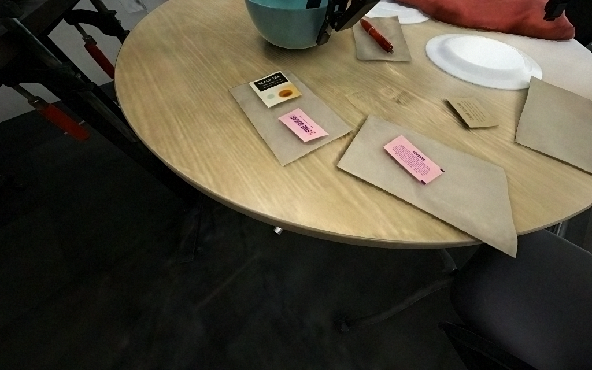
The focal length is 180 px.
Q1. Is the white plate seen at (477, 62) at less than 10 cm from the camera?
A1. no

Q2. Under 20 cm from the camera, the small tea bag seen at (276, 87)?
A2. no

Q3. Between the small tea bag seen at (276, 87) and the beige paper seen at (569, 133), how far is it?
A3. 39.3 cm

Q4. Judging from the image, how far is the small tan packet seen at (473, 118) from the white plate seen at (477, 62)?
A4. 14.5 cm

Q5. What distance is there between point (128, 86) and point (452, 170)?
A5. 46.0 cm

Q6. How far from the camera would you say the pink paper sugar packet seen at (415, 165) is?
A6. 20.2 cm

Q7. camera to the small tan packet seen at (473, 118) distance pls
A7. 24.5 cm

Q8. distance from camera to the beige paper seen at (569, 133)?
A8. 23.7 cm

